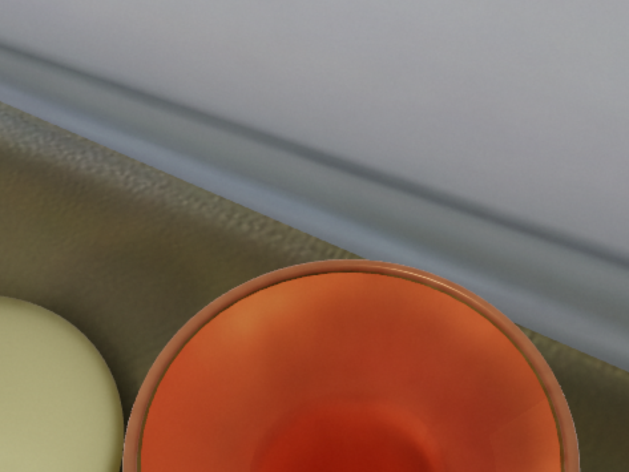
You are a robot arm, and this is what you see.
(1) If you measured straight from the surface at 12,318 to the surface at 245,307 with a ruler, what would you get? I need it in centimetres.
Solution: 11.6 centimetres
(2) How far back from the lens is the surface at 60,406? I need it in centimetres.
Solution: 16.7 centimetres
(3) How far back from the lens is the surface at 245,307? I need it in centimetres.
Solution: 7.9 centimetres
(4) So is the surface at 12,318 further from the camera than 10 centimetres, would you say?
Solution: yes
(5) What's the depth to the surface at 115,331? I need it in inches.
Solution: 7.6 inches
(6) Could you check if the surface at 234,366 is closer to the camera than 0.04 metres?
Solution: no
